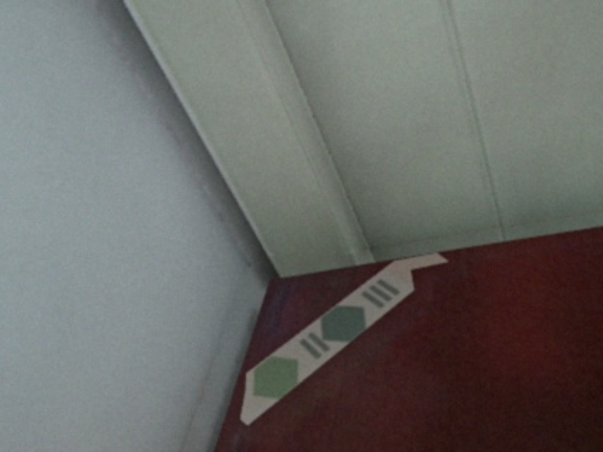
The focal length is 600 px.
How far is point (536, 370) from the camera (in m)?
0.31
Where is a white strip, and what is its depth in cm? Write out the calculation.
Location: (334, 326)
Edges: (243, 402), (425, 254)
Span in pixels = √((425 - 243)² + (402 - 254)²) = 235 px
Actual span ≈ 15.1 cm
Distance = focal length · actual span / span in pixels = 600 · 15.1 / 235 = 38.6 cm
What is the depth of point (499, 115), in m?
0.38
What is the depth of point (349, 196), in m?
0.43
